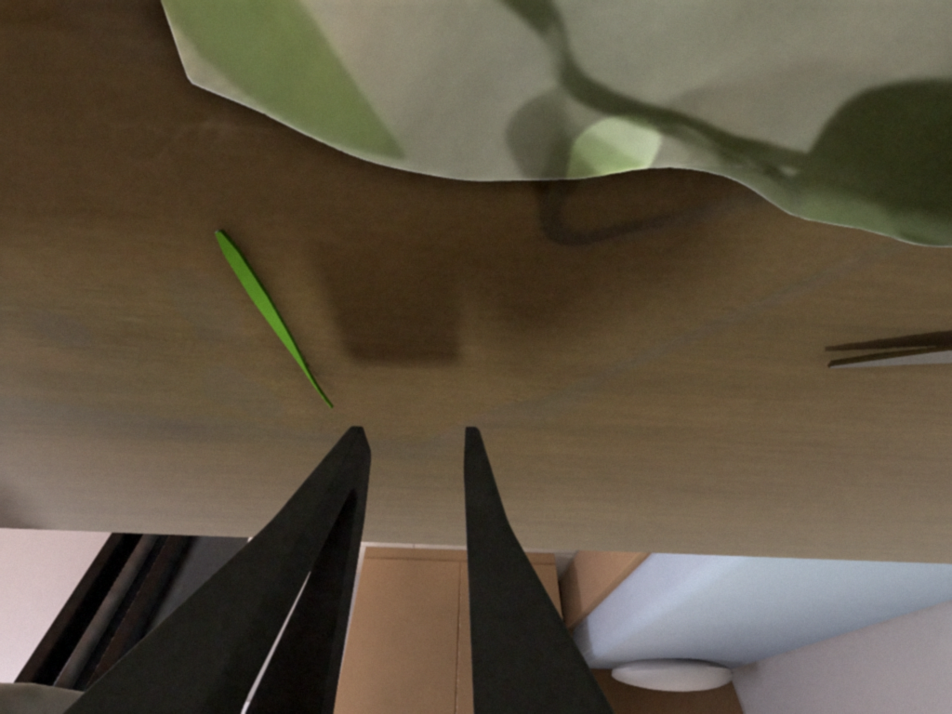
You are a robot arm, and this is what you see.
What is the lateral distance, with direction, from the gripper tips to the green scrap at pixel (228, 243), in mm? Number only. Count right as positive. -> -63
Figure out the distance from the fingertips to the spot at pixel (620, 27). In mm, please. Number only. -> 96
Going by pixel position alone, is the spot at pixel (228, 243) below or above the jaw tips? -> above
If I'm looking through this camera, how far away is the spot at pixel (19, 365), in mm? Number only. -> 172
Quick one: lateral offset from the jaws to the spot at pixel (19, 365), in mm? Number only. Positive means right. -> -181
